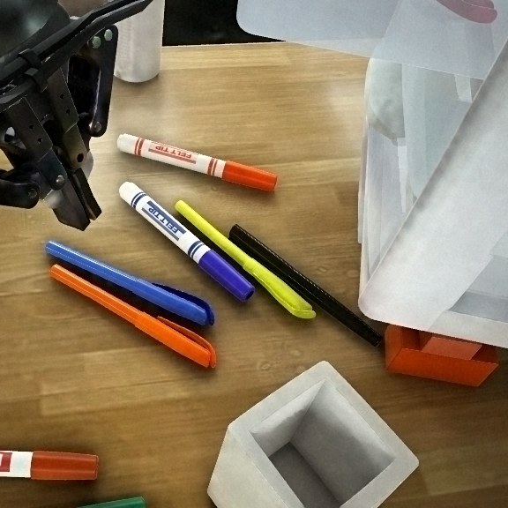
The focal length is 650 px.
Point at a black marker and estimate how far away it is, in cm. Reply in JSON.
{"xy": [306, 285], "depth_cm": 47.2}
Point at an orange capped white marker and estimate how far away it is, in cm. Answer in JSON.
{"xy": [147, 151], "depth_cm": 54.3}
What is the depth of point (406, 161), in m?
0.381
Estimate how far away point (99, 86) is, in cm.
34.2
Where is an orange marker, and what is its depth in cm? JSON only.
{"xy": [108, 302], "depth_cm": 45.1}
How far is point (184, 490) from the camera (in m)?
0.387
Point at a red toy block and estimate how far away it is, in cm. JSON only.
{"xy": [464, 354], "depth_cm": 41.4}
